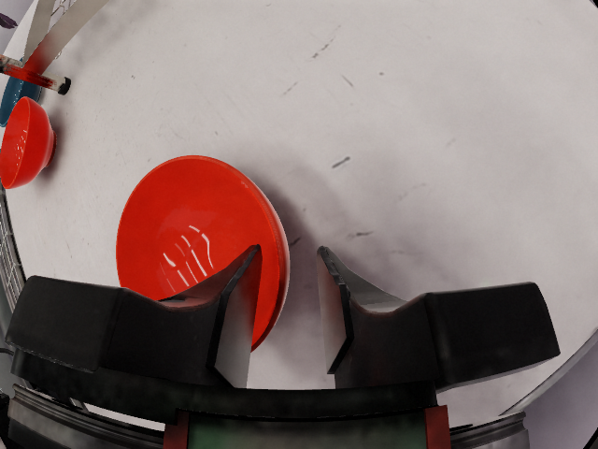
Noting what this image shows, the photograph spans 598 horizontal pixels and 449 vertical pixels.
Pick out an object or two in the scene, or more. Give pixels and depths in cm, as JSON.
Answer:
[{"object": "silver dish rack", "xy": [67, 27], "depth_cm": 19.1}, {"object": "red bowl", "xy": [36, 138], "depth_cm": 23.0}]

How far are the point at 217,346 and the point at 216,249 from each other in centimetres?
12.7

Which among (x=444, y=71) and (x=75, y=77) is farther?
(x=75, y=77)

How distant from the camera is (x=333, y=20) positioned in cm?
18.0

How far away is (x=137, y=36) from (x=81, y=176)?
0.525ft

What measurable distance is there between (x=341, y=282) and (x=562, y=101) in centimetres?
19.6

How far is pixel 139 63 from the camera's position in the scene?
0.769 feet

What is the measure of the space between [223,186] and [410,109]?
123mm

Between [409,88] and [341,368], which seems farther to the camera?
[409,88]

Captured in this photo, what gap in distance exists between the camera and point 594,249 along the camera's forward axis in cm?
12.8

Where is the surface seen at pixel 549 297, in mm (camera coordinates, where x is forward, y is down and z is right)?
(139, 47, 160)

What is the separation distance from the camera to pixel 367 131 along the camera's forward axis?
175 millimetres

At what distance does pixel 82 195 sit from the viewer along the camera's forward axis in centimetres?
25.7

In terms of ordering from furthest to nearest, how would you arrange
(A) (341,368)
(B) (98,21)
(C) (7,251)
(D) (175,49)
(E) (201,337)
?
(C) (7,251), (B) (98,21), (D) (175,49), (A) (341,368), (E) (201,337)

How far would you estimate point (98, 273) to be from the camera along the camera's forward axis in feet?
0.815

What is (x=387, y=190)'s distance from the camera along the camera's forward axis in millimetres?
172

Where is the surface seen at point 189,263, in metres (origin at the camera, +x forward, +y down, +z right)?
(0.195, 0.027, -0.075)

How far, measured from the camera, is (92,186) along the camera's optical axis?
25.1 centimetres
